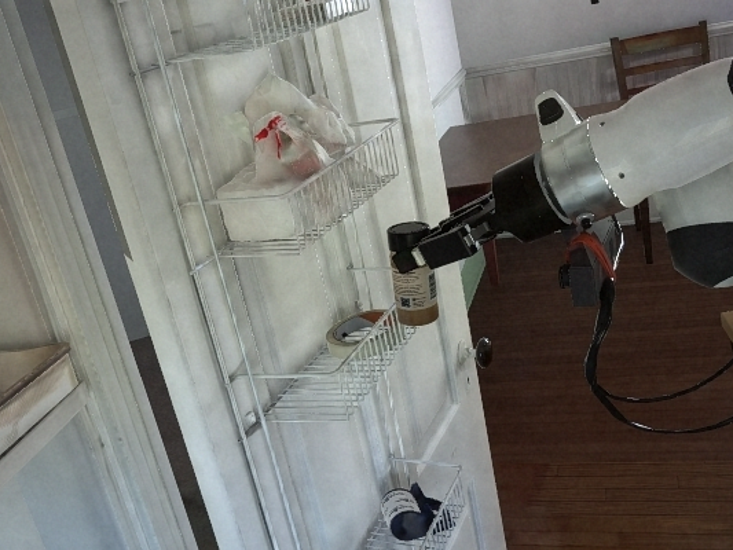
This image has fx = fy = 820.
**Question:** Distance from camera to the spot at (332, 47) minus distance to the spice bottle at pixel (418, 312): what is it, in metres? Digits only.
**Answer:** 0.262

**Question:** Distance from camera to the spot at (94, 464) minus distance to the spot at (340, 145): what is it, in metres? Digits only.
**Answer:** -0.174

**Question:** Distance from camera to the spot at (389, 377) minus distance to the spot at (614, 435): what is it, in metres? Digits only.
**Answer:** -1.332

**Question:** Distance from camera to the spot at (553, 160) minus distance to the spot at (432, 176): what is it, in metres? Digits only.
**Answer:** -0.684

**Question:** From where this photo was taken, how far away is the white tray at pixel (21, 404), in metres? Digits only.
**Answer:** 0.654

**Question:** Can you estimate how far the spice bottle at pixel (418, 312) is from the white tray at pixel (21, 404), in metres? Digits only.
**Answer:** 0.385

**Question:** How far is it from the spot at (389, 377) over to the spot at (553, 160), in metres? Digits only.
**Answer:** 0.586

